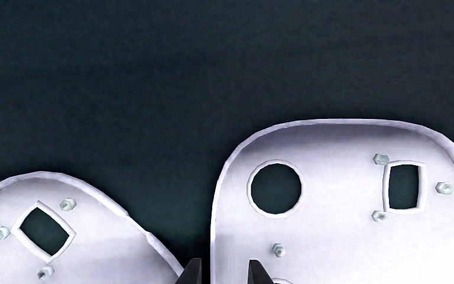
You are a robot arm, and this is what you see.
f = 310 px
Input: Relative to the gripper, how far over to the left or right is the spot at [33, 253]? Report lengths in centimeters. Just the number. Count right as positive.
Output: -7.8
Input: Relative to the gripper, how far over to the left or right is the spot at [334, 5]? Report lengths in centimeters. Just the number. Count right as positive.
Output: 4.6
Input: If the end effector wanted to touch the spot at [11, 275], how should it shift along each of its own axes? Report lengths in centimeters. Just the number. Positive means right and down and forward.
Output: [-8.8, 1.9, 1.8]
